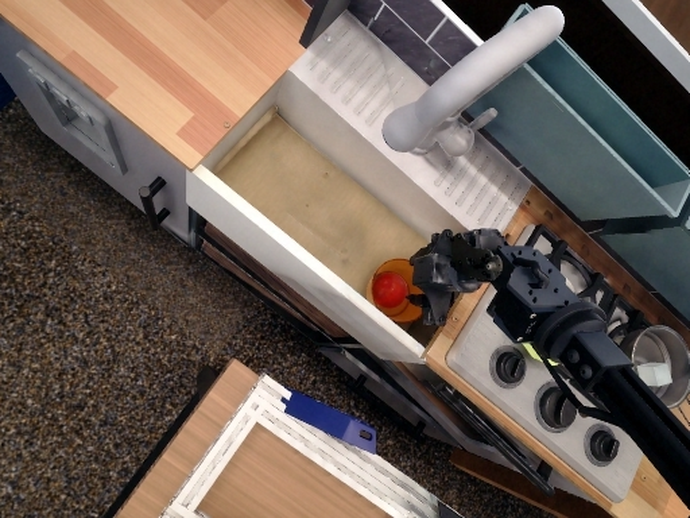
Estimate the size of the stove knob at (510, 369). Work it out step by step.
Actual span ≈ 3.6 cm
Edge pixels: (510, 352), (510, 384)
Span in the image = 384 - 352 = 32 px
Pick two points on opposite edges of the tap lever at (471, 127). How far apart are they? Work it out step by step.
Actual span ≈ 6.9 cm
Edge pixels: (447, 154), (491, 107)
Span in the image = √((491 - 447)² + (154 - 107)²) = 64 px
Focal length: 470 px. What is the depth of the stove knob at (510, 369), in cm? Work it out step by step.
Distance = focal length · actual span / span in the image = 470 · 3.6 / 32 = 52.9 cm
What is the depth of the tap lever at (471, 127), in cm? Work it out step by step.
Distance = focal length · actual span / span in the image = 470 · 6.9 / 64 = 50.7 cm
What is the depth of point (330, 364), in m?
1.033
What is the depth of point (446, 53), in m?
0.529
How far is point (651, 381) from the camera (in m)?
0.562
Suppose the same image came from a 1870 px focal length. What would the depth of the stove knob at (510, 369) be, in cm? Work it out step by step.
Distance = focal length · actual span / span in the image = 1870 · 3.6 / 32 = 210.4 cm
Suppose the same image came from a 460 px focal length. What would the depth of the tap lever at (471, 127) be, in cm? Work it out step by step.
Distance = focal length · actual span / span in the image = 460 · 6.9 / 64 = 49.6 cm
